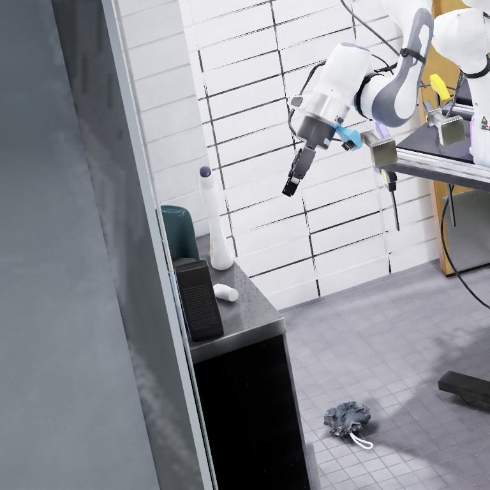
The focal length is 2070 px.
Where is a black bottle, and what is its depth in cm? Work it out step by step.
Location: (197, 293)
Endpoints: (189, 262), (206, 330)
Size in pixels = √((206 - 189)² + (330 - 262)²) = 70 px
Physical size ≈ 14.7 cm
Distance from the camera = focal length · physical size / size in pixels = 2070 · 14.7 / 70 = 434.7 cm
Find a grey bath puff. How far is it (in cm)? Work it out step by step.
Location: (344, 415)
Endpoints: (345, 438), (359, 405)
Size in pixels = √((359 - 345)² + (438 - 405)²) = 36 px
Physical size ≈ 9.9 cm
Distance from the camera = focal length · physical size / size in pixels = 2070 · 9.9 / 36 = 569.2 cm
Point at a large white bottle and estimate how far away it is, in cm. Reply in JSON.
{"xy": [221, 247], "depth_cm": 442.7}
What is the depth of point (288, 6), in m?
5.709
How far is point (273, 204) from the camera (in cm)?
595.1
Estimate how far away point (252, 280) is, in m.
6.033
